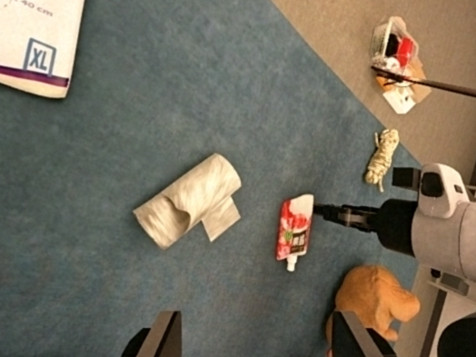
Q: How far past the fingertips, in the pointing direction, is the red white spouted pouch seen at <296, 219>? Round it. Tell me briefly.
A: Approximately 0.40 meters.
Q: How much further along its pointing direction must the tool tip go to reach the level of the point at <100, 144>? Round it. Tell me briefly.
A: Around 0.23 meters forward.
Q: Figure out the distance from the fingertips to the point at <2, 86>. Round it. Answer in a sentence.
A: I estimate 0.35 meters.
Q: From the wrist camera, does the red white spouted pouch seen at <296, 219> show up left or right of the gripper? Tell me briefly.
A: Right, I think.
